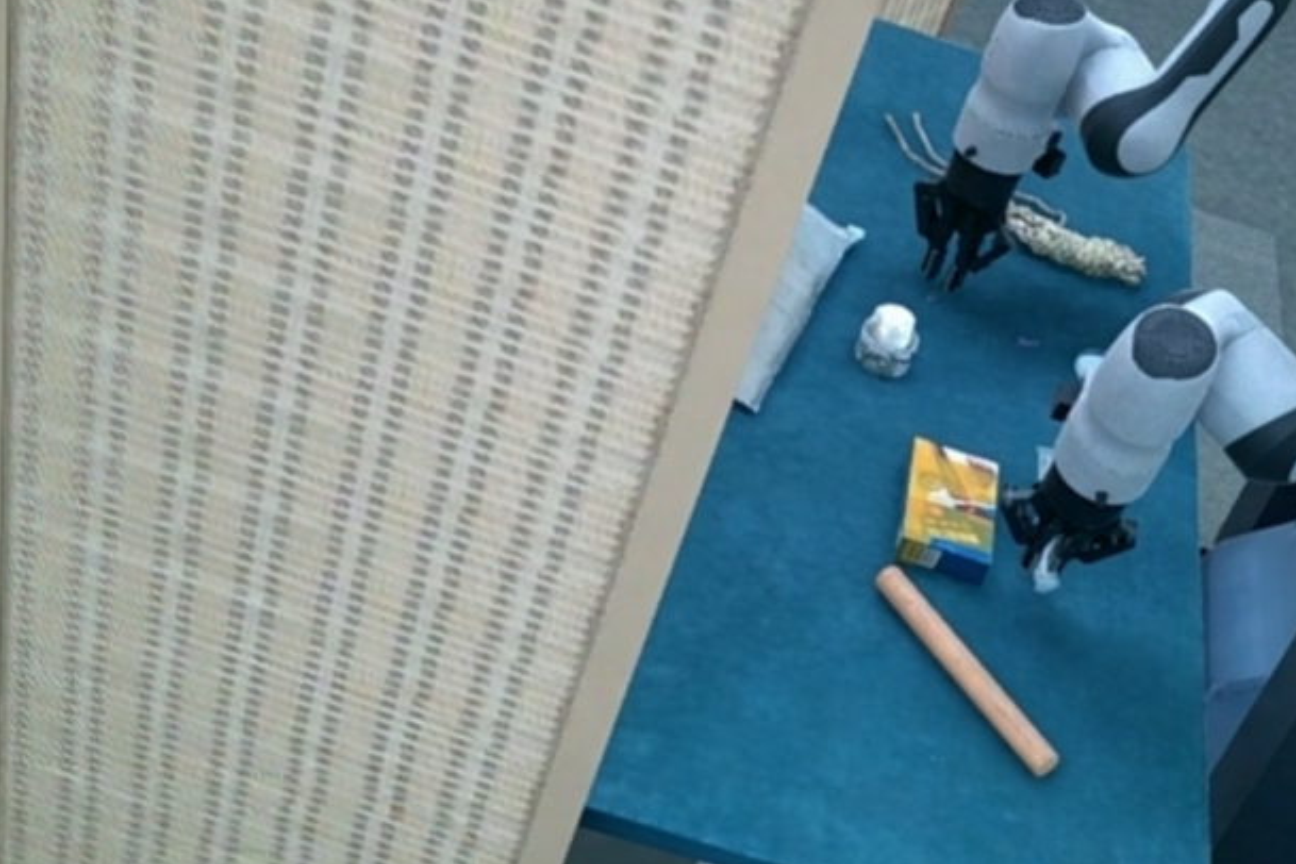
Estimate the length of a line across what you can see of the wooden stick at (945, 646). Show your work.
Real size: about 24.1 cm
Endpoints: (882, 572), (1050, 770)
Size in the image = sqrt((1050 - 882)^2 + (770 - 572)^2) = 260 px
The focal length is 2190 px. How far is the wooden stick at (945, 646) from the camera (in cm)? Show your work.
Distance from the camera = focal length * real size / size in the image = 2190 * 24.1 / 260 = 203.0 cm
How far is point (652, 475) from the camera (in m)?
1.436
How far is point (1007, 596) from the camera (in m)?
2.036
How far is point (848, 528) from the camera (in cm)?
204.5
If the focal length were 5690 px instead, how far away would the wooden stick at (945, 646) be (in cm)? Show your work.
Distance from the camera = focal length * real size / size in the image = 5690 * 24.1 / 260 = 527.4 cm
